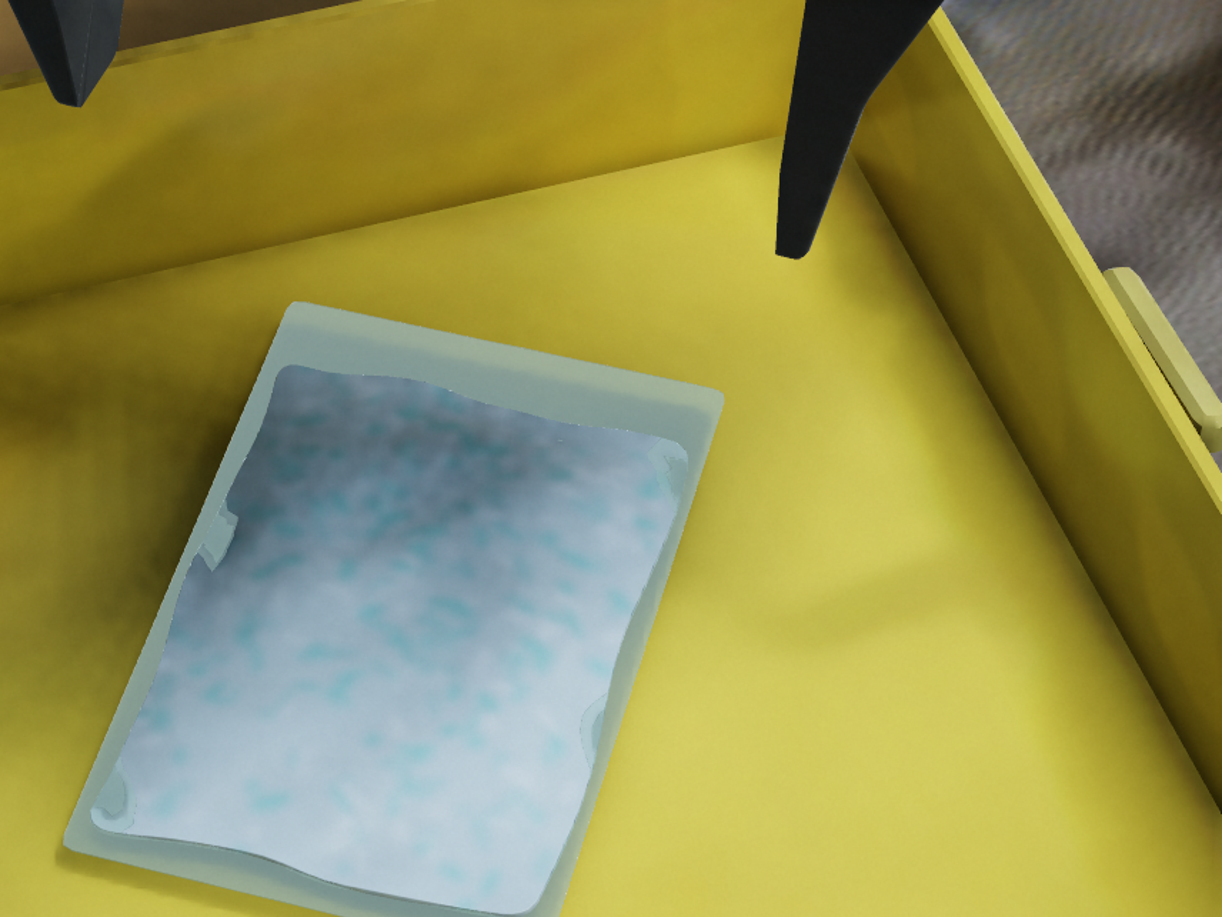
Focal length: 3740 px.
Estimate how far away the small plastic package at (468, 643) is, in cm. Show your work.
Actual span ≈ 6.6 cm
Edge pixels: (184, 552), (629, 695)
Apparent span = √((629 - 184)² + (695 - 552)²) = 467 px
Depth = focal length · actual span / apparent span = 3740 · 6.6 / 467 = 52.9 cm
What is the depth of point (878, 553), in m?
0.53
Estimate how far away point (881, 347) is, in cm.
55.1
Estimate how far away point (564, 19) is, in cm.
54.6
